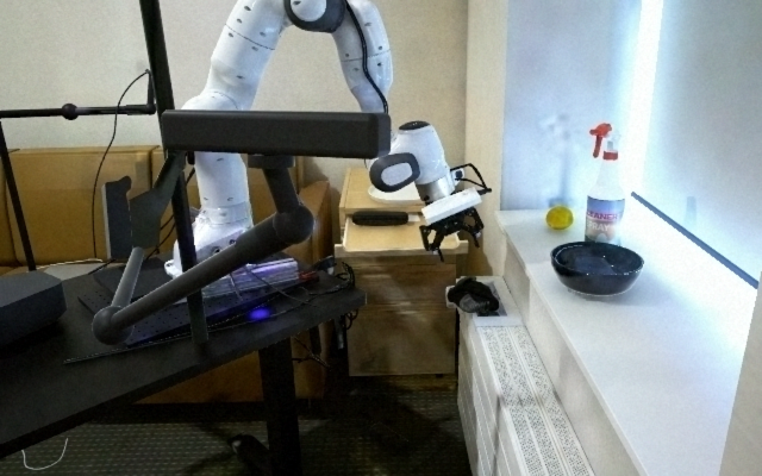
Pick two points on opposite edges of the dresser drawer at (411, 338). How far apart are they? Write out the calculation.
Physical size ≈ 38.2 cm
Edge pixels: (347, 340), (454, 337)
Apparent size = √((454 - 347)² + (340 - 337)²) = 107 px
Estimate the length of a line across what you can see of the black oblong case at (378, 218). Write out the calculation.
Physical size ≈ 18.2 cm
Edge pixels: (351, 218), (408, 218)
Apparent size = 408 - 351 = 57 px
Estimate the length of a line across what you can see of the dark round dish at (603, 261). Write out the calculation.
Physical size ≈ 16.9 cm
Edge pixels: (553, 268), (642, 268)
Apparent size = 642 - 553 = 89 px
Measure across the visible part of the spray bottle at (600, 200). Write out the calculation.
Physical size ≈ 8.3 cm
Edge pixels: (587, 199), (624, 203)
Apparent size = √((624 - 587)² + (203 - 199)²) = 37 px
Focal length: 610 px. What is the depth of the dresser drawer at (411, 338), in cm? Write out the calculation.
Distance from the camera = focal length × physical size / apparent size = 610 × 38.2 / 107 = 217.8 cm
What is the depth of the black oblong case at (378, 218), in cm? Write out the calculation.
Distance from the camera = focal length × physical size / apparent size = 610 × 18.2 / 57 = 194.8 cm
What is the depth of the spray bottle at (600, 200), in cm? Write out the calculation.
Distance from the camera = focal length × physical size / apparent size = 610 × 8.3 / 37 = 136.8 cm
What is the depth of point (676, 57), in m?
1.508
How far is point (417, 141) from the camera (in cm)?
133.5
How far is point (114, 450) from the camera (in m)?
2.017
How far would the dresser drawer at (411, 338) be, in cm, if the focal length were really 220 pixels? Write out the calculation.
Distance from the camera = focal length × physical size / apparent size = 220 × 38.2 / 107 = 78.5 cm
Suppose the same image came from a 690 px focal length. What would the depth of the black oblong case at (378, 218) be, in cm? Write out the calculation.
Distance from the camera = focal length × physical size / apparent size = 690 × 18.2 / 57 = 220.3 cm
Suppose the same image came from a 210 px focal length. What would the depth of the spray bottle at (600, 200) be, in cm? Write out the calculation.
Distance from the camera = focal length × physical size / apparent size = 210 × 8.3 / 37 = 47.1 cm
